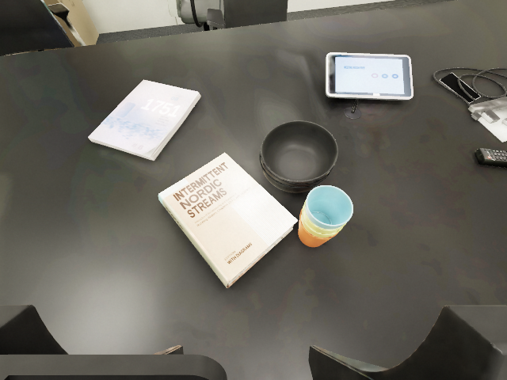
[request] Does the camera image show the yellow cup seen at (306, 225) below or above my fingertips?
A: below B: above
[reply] B
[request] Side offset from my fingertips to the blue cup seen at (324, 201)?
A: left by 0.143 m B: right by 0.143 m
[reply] B
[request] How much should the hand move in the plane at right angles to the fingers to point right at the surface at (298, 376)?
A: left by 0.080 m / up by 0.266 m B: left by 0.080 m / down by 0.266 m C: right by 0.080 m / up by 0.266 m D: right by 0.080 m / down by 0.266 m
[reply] D
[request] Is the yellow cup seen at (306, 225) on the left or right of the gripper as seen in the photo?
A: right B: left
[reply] A
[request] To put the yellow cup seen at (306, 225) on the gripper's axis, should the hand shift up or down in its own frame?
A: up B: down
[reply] B
